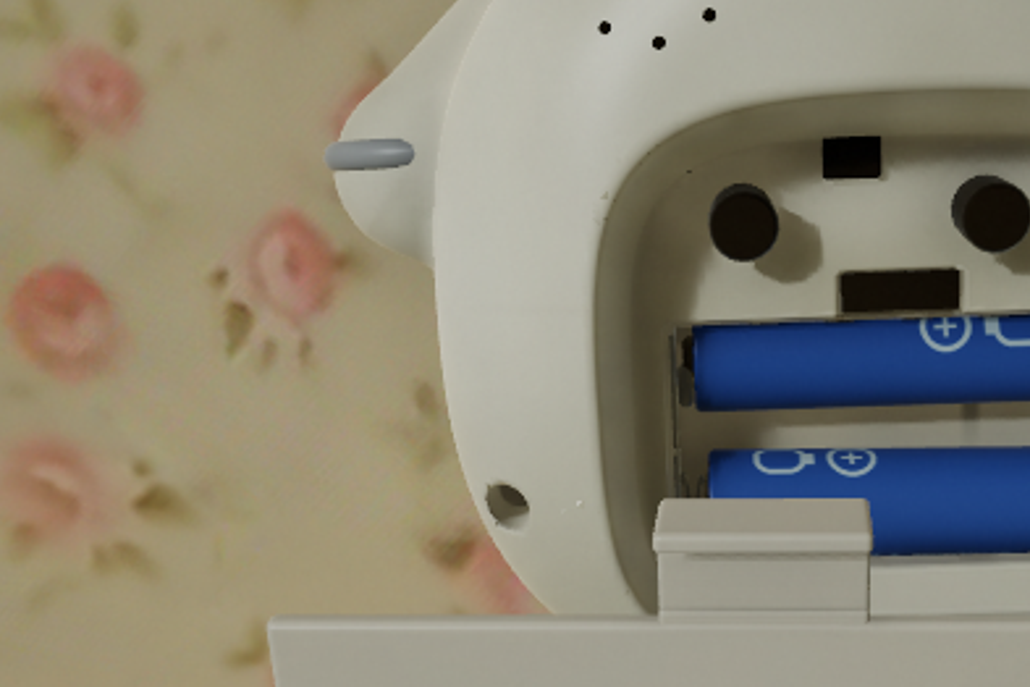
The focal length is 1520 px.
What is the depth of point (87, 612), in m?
0.26
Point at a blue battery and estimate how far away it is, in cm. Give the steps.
Position in the image: (766, 384)
Edges: (887, 320), (890, 406)
Size in the image = sqrt((890 - 887)**2 + (406 - 320)**2) = 86 px
Actual size ~ 1.1 cm
Distance = focal length * actual size / size in the image = 1520 * 1.1 / 86 = 19.4 cm
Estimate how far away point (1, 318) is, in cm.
24.9
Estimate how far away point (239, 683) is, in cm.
25.8
